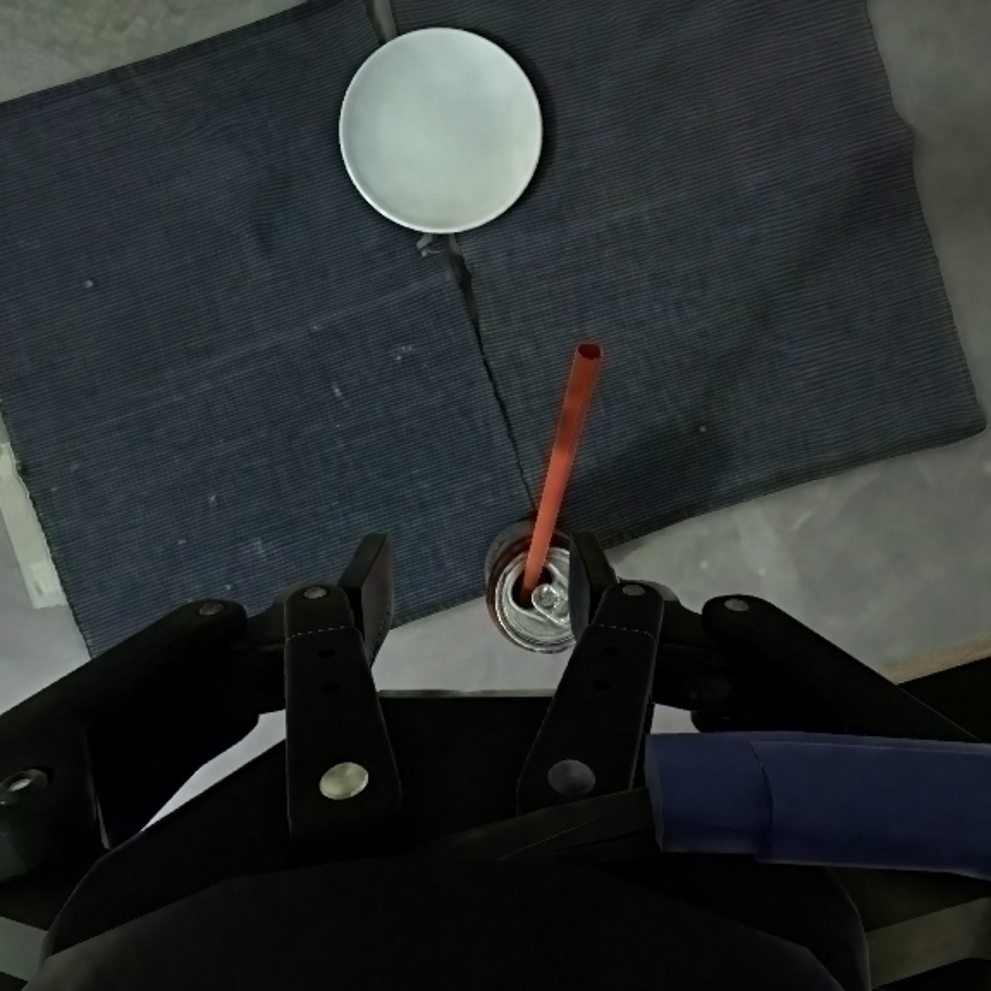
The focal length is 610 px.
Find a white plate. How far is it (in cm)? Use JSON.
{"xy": [410, 116], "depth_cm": 42.4}
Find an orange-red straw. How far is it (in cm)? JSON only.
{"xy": [560, 473], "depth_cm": 23.7}
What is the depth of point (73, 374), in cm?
42.8
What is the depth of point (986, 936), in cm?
6.9
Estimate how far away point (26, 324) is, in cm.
42.6
